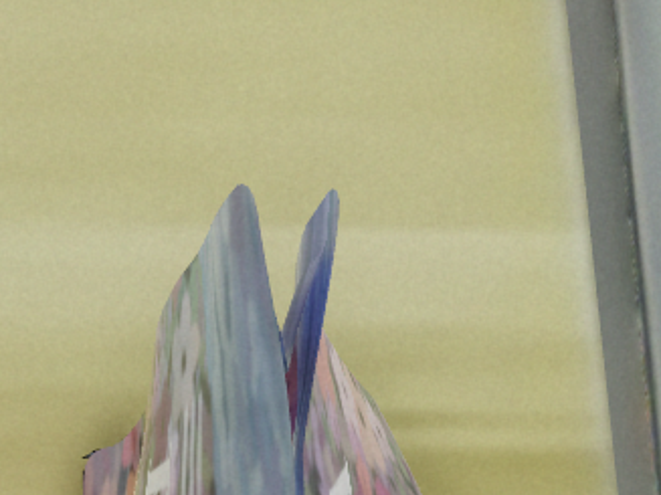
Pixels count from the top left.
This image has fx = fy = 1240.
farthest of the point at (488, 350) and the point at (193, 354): point at (488, 350)
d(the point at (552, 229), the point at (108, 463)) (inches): 4.7
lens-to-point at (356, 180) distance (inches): 11.6
